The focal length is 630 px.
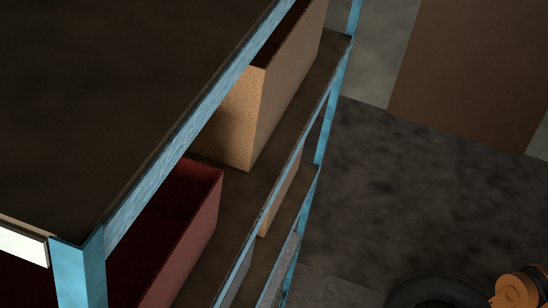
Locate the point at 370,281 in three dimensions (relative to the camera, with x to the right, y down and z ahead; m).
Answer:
(0.421, 0.557, 2.775)

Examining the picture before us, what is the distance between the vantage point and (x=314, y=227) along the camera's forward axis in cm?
296.2

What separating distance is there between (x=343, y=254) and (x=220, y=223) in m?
1.845

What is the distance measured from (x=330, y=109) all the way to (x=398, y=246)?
1.347 meters

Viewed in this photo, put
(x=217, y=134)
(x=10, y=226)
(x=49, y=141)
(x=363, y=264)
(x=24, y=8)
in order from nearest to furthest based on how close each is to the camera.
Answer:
1. (x=10, y=226)
2. (x=49, y=141)
3. (x=24, y=8)
4. (x=217, y=134)
5. (x=363, y=264)

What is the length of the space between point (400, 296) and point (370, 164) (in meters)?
0.919

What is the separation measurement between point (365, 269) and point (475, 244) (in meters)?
0.594

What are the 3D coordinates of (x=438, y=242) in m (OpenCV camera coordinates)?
(0.779, 0.419, 2.999)

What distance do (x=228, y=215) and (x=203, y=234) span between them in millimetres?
112

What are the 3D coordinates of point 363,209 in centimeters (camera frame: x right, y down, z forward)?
(43.4, 27.2, 309.1)

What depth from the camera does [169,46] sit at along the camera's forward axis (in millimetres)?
624

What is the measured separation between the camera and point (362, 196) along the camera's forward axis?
10.356ft

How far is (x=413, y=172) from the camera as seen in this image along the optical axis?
3.344 m

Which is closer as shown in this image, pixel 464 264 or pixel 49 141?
pixel 49 141

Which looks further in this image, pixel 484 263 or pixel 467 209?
pixel 467 209

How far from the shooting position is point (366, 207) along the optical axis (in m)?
3.105

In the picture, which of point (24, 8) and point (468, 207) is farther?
point (468, 207)

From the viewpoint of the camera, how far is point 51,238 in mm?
424

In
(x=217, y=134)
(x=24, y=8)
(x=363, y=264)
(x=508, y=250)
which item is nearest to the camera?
(x=24, y=8)

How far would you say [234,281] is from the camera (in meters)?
1.445

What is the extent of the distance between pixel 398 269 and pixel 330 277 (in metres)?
0.324

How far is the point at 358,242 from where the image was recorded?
2930mm

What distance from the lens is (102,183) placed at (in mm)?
478
